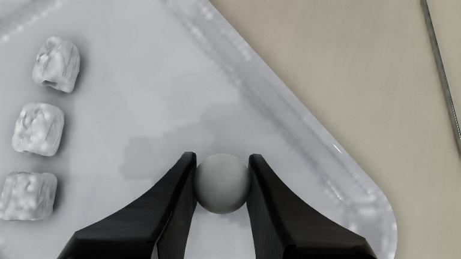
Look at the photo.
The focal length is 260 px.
Prompt: Up or down, and how much, to bring the fingers in line with the metal skewer near [454, 116] in the wrist camera picture, in centimeters?
Response: up 0.7

Prompt: How far must the jaws travel forward to reach the level of the metal skewer near [454, 116], in centimeters?
Response: 4.6

Prompt: State the lateral offset of the metal skewer near [454, 116] with respect to the gripper tips. I need it in centimeters.
Response: right 15.0

